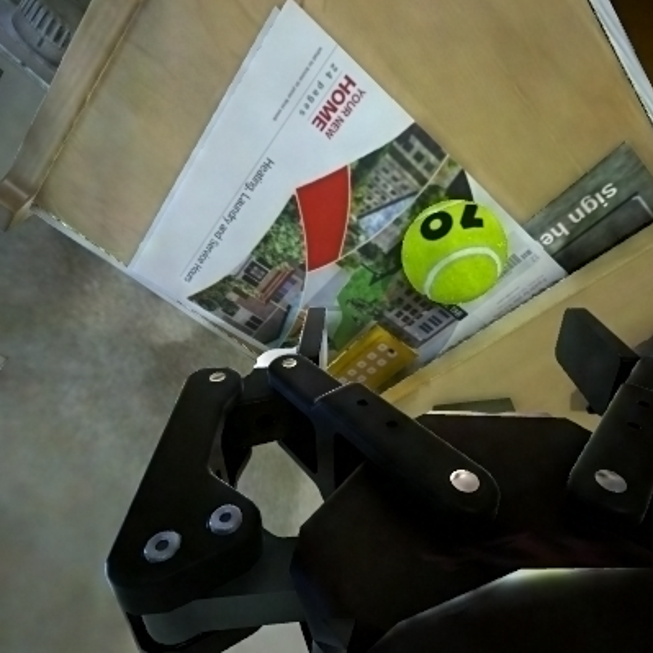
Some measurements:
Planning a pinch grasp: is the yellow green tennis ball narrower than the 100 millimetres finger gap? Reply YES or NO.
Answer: YES
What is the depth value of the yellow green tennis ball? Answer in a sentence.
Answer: It's roughly 242 millimetres from the lens.
